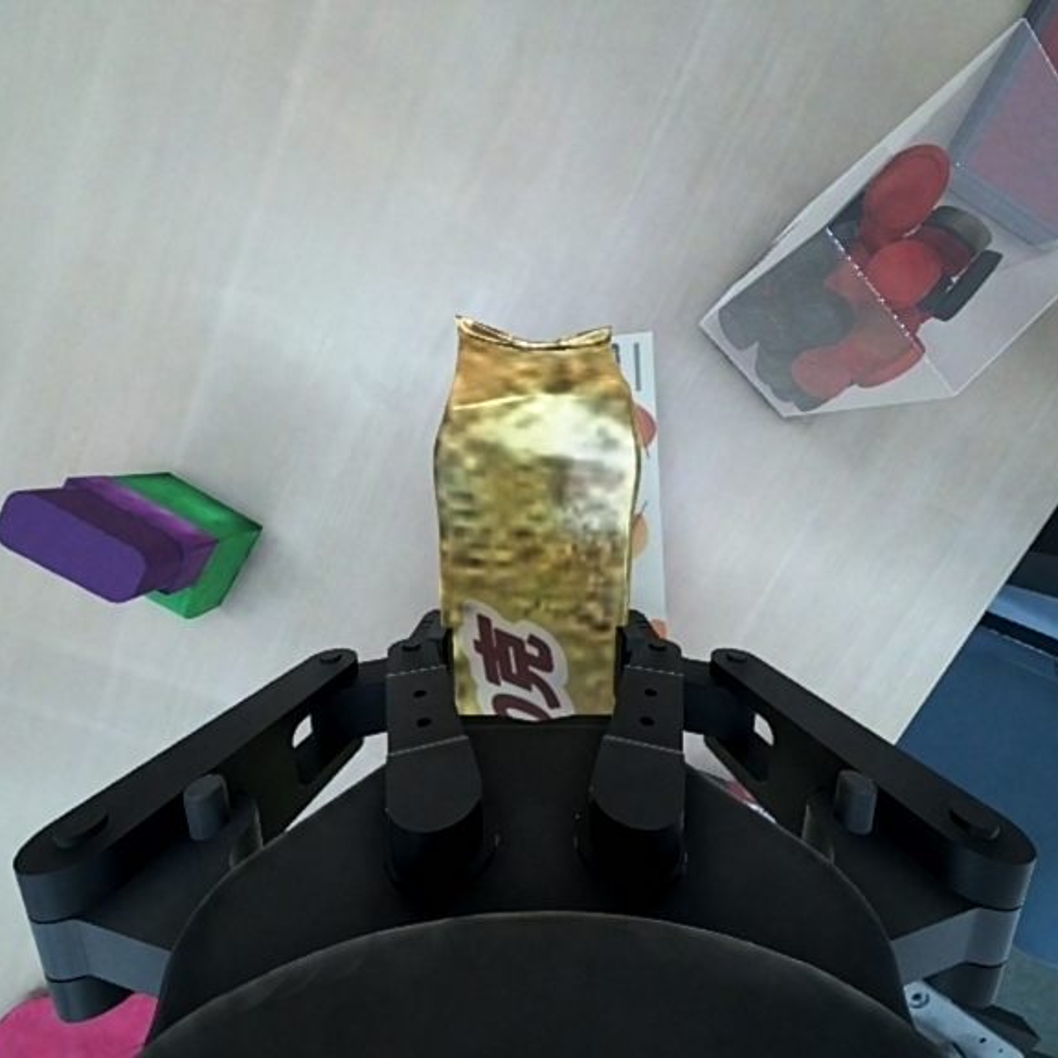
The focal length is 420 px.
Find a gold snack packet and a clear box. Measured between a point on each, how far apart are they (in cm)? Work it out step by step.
Gold snack packet: at (522, 542), depth ~ 11.9 cm
Clear box: at (939, 248), depth ~ 14.1 cm
Offset across the image ~ 17.1 cm
Depth offset = 14.1 - 11.9 = 2.2 cm
Total distance = sqrt(offset across the image**2 + depth offset**2) = sqrt(17.1**2 + 2.2**2) = 17.2 cm
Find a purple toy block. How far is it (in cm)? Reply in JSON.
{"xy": [125, 548], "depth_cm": 18.0}
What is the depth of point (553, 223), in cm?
23.2
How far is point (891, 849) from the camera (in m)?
0.06
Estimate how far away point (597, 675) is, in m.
0.13
